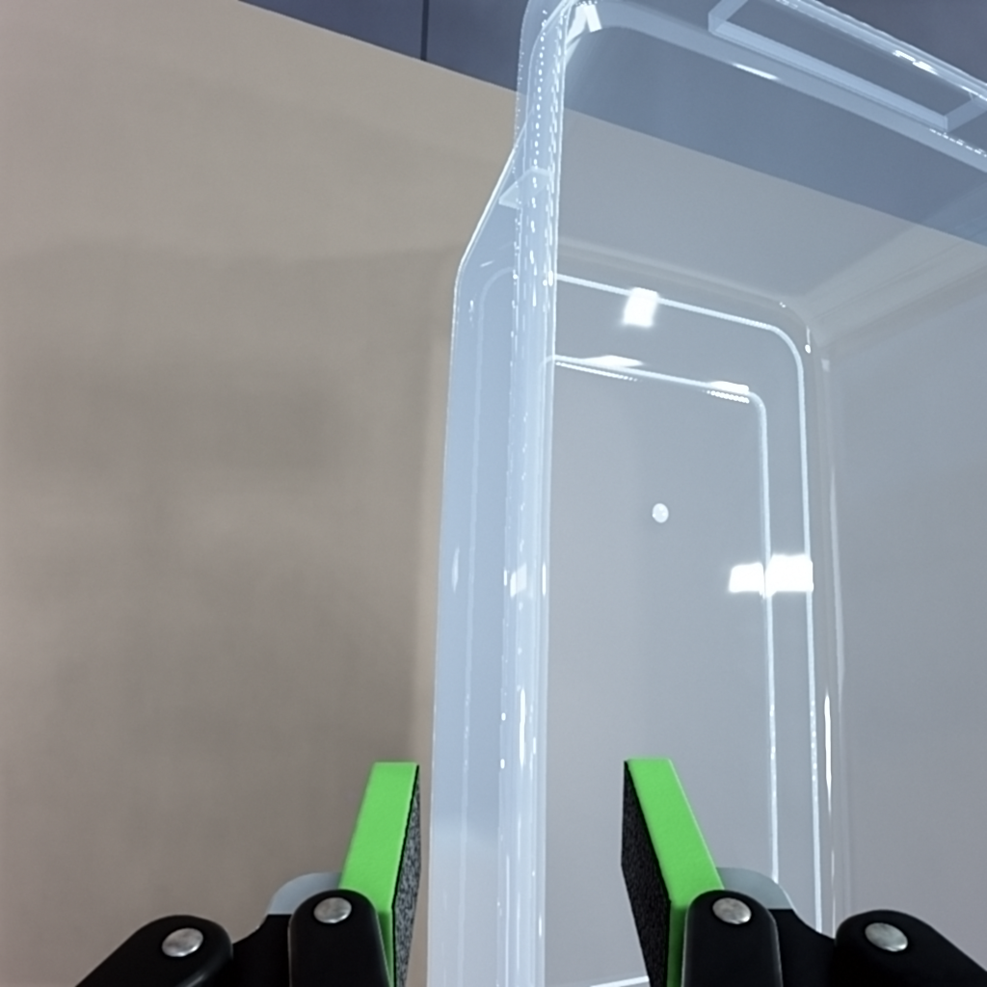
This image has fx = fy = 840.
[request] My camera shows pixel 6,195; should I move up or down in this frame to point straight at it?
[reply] up
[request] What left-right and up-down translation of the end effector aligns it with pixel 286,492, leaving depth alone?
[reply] left: 6.4 centimeters, up: 4.7 centimeters
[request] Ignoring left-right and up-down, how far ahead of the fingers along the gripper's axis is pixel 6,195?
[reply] around 8.0 centimeters
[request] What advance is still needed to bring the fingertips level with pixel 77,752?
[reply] around 4.5 centimeters
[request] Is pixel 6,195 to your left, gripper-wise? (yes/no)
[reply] yes
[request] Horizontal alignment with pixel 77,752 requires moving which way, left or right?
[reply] left
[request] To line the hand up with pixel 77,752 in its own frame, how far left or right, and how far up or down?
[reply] left: 10.8 centimeters, down: 1.1 centimeters
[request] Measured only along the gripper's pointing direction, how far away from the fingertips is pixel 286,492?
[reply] around 8.8 centimeters
